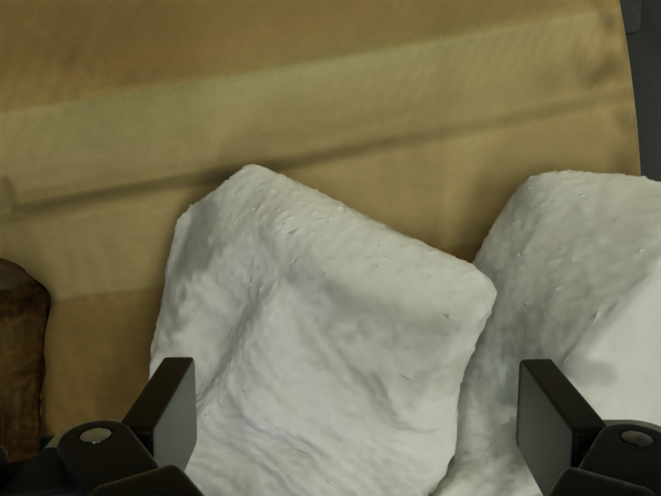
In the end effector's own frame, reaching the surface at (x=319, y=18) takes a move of 0.9 centimeters left, 9.1 centimeters up and 6.9 centimeters forward.
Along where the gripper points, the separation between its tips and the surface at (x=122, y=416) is 7.9 centimeters.
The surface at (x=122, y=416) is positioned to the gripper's left.
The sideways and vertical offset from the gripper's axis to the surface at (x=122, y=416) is 8.1 centimeters left and 4.6 centimeters down.
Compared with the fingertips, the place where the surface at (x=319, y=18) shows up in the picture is higher.
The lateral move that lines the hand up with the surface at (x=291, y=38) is 1.8 centimeters left.
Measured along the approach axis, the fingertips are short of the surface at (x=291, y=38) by 7.0 centimeters.
